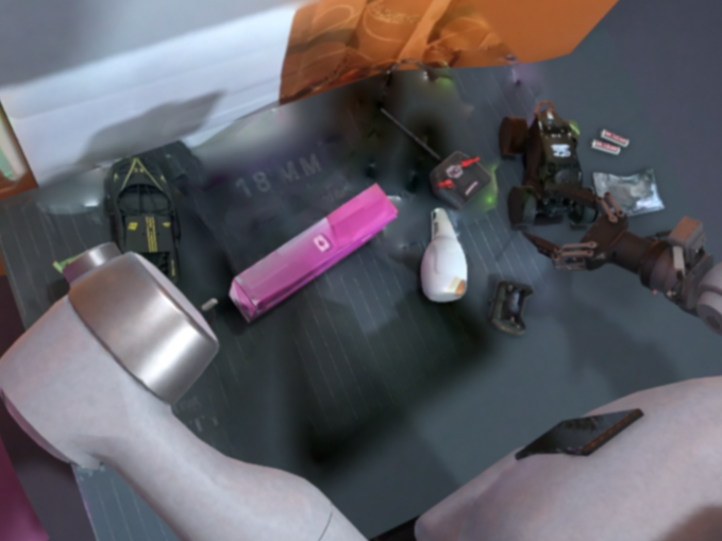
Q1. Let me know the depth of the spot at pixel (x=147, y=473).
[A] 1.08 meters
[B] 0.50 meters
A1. [B] 0.50 meters

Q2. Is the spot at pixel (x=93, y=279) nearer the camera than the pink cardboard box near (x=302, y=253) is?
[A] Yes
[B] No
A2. [A] Yes

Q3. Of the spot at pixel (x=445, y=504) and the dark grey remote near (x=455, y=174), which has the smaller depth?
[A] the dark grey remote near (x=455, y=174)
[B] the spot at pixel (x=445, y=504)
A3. [B] the spot at pixel (x=445, y=504)

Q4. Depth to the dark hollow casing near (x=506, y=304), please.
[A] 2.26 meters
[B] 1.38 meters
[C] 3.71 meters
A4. [B] 1.38 meters

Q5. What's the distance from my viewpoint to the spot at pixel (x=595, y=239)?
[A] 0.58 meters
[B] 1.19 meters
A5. [B] 1.19 meters

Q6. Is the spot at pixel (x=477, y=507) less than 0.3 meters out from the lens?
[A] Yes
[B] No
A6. [B] No

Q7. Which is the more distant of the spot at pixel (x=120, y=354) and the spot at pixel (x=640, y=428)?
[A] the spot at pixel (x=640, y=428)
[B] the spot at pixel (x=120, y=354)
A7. [A] the spot at pixel (x=640, y=428)

